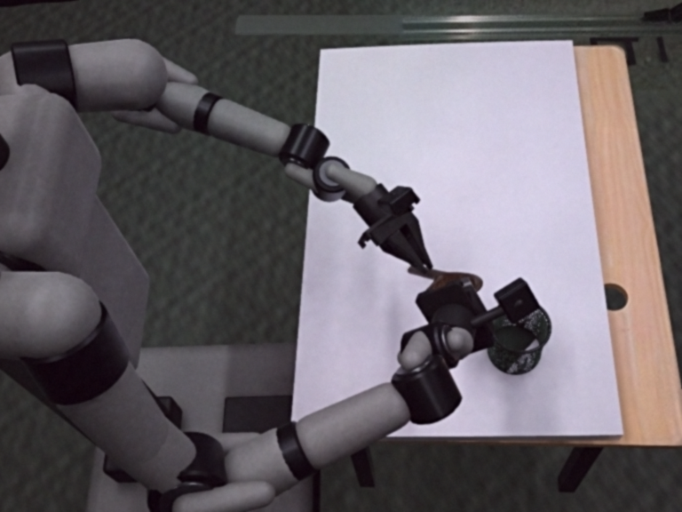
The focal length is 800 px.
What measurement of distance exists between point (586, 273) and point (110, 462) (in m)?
0.99

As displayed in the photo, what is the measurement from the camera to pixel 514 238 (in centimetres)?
135.7

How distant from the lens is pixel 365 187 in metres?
1.17

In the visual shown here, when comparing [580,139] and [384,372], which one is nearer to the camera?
[384,372]

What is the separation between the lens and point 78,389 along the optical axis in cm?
72.9

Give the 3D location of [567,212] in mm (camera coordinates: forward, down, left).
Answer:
(1373, -76, -391)

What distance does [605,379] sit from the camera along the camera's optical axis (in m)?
1.22

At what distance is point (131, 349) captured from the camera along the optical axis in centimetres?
109.7

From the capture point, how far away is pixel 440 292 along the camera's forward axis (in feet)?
3.30

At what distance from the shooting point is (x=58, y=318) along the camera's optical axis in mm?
694

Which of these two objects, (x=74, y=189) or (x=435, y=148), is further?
(x=435, y=148)

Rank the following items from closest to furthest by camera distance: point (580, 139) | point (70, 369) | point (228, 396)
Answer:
point (70, 369), point (580, 139), point (228, 396)

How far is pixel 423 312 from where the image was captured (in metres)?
1.03

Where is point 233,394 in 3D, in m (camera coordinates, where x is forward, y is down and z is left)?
(1.730, 0.299, 0.232)

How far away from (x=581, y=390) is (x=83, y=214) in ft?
2.53

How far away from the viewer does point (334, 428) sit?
0.87m

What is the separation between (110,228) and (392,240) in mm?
392

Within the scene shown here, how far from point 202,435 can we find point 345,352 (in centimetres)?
42.5

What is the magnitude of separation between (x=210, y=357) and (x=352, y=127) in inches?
24.55

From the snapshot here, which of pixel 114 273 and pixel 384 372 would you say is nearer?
pixel 114 273

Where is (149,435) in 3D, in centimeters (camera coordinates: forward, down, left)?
(80.4, 18.0, 19.3)

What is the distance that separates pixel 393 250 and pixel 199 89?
0.39 meters

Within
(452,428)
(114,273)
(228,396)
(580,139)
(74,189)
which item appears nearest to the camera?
(74,189)
